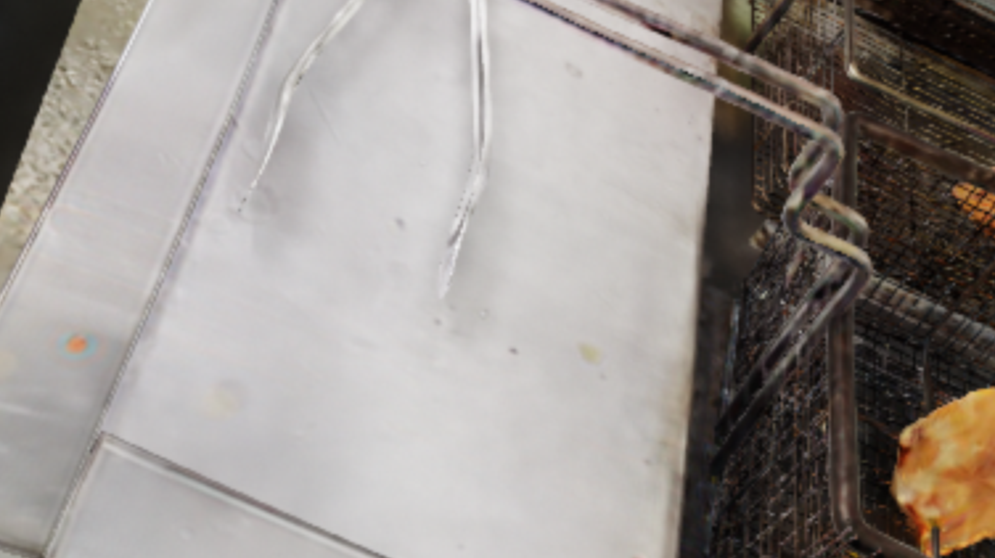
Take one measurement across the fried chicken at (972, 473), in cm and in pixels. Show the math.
Actual size ≈ 6.5 cm
Edges: (955, 402), (987, 536)
Size in pixels = √((987 - 955)² + (536 - 402)²) = 138 px
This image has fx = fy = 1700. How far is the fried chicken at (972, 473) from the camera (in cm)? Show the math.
Distance = focal length · actual size / size in pixels = 1700 · 6.5 / 138 = 80.1 cm
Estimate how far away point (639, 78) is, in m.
0.897
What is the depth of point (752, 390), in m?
0.765
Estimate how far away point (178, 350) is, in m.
0.664
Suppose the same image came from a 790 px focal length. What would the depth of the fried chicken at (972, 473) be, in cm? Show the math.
Distance = focal length · actual size / size in pixels = 790 · 6.5 / 138 = 37.2 cm
